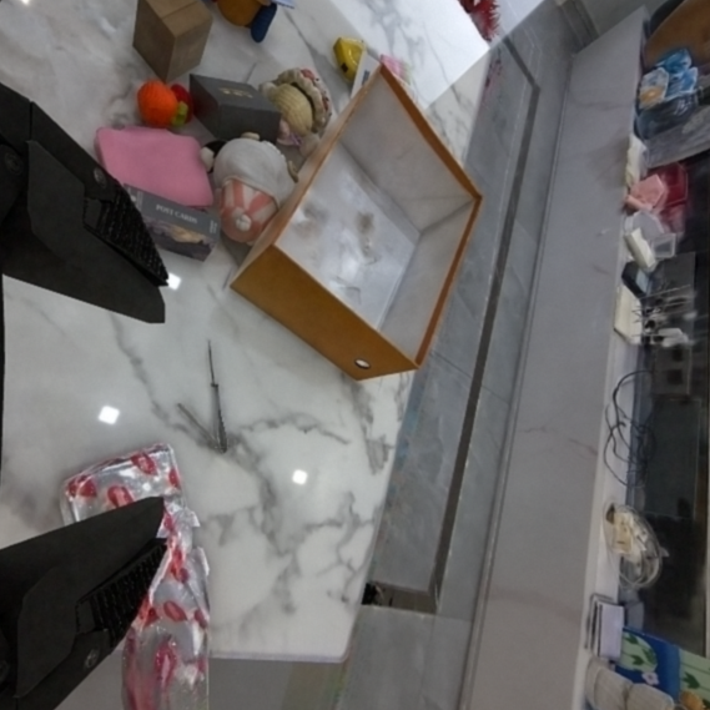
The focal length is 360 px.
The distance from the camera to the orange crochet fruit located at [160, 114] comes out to 14.7 inches.
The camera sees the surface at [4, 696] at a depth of 2.6 inches.
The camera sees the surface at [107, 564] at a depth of 4.1 inches.
